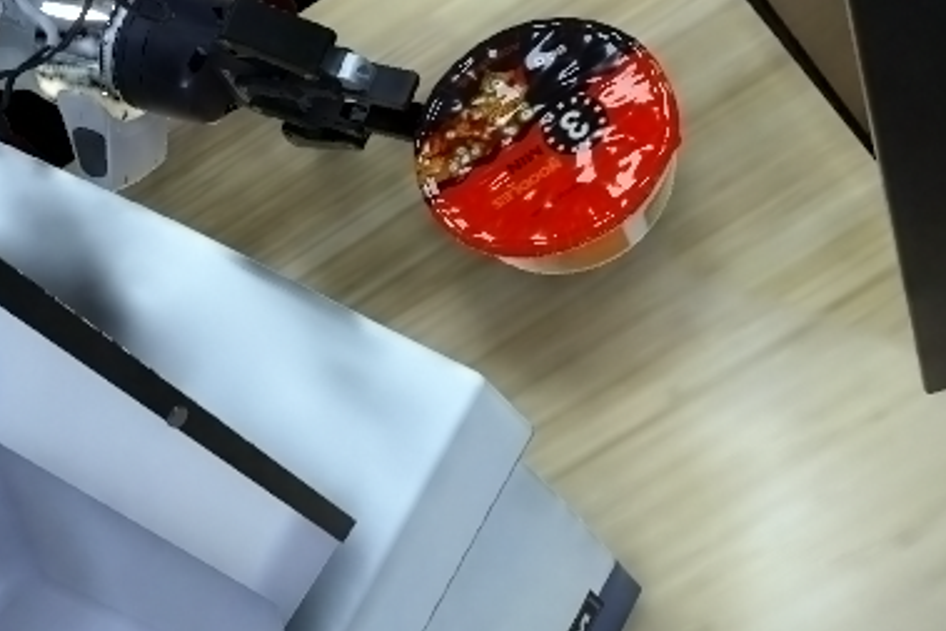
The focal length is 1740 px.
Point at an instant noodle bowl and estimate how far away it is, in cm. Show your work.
Location: (532, 115)
Opposite edges: (414, 145), (678, 145)
Size in the image = 678 − 414 = 264 px
True size ≈ 14.2 cm
Depth = focal length × true size ÷ size in the image = 1740 × 14.2 ÷ 264 = 93.6 cm
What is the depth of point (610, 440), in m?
0.912
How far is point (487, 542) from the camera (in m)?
0.675
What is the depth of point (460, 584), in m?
0.668
